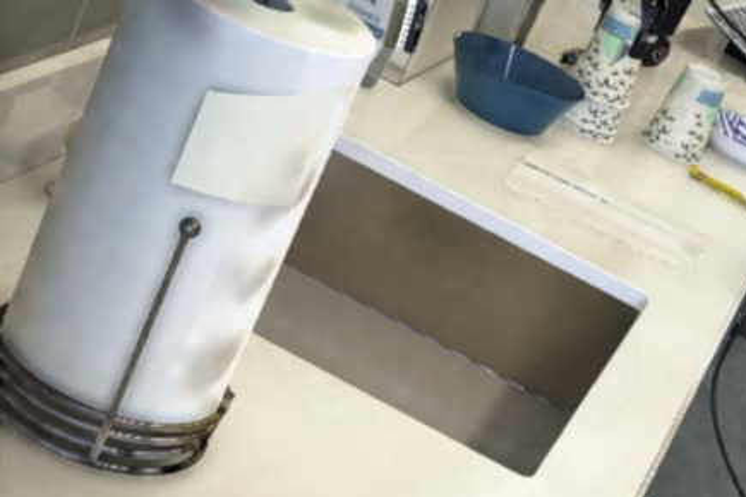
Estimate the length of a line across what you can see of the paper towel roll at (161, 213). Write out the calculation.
Real size ≈ 15.4 cm
Opposite edges: (60, 172), (281, 262)
Apparent size = √((281 − 60)² + (262 − 172)²) = 239 px
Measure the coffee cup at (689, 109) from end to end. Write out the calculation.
Real size ≈ 13.4 cm
Opposite edges: (666, 155), (710, 68)
Apparent size = √((710 − 666)² + (155 − 68)²) = 97 px
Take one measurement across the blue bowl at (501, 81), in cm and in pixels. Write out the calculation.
Real size ≈ 14.6 cm
Opposite edges: (454, 60), (564, 114)
Apparent size = √((564 − 454)² + (114 − 60)²) = 123 px
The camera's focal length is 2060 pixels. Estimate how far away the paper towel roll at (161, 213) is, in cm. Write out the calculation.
Depth = focal length × real size / apparent size = 2060 × 15.4 / 239 = 132.7 cm
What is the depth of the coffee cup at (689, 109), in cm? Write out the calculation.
Depth = focal length × real size / apparent size = 2060 × 13.4 / 97 = 284.6 cm
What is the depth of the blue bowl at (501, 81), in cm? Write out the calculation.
Depth = focal length × real size / apparent size = 2060 × 14.6 / 123 = 244.5 cm
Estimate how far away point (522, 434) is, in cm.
213.0
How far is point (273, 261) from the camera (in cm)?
136.7
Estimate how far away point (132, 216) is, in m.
1.307
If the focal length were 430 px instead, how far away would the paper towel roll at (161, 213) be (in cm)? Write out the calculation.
Depth = focal length × real size / apparent size = 430 × 15.4 / 239 = 27.7 cm
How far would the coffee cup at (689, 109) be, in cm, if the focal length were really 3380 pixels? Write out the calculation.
Depth = focal length × real size / apparent size = 3380 × 13.4 / 97 = 466.9 cm
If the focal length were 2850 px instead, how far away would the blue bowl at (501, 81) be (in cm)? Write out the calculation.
Depth = focal length × real size / apparent size = 2850 × 14.6 / 123 = 338.3 cm
